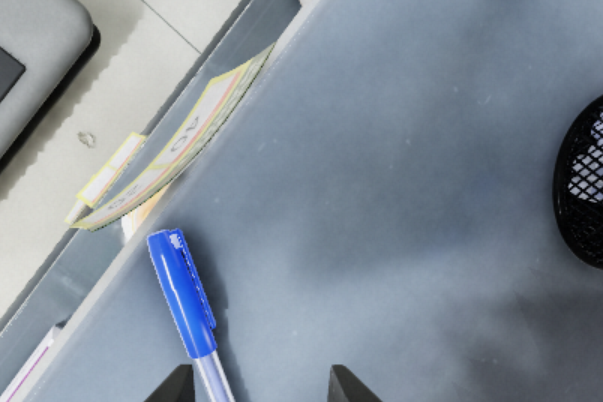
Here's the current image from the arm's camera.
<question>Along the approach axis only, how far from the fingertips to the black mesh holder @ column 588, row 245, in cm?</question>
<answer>Roughly 11.8 cm.</answer>
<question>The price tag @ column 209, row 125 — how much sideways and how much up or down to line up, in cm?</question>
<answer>2.0 cm to the left and 2.7 cm up, roughly.</answer>
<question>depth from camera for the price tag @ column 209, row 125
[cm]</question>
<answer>The depth is 20.9 cm.</answer>
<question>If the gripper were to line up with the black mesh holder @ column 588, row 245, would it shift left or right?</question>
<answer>Hmm, right.</answer>
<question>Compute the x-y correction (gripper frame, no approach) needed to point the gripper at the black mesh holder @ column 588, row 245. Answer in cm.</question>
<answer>Aligning the claw with the black mesh holder @ column 588, row 245 in gripper coordinates takes 14.5 cm to the right and 2.3 cm down.</answer>
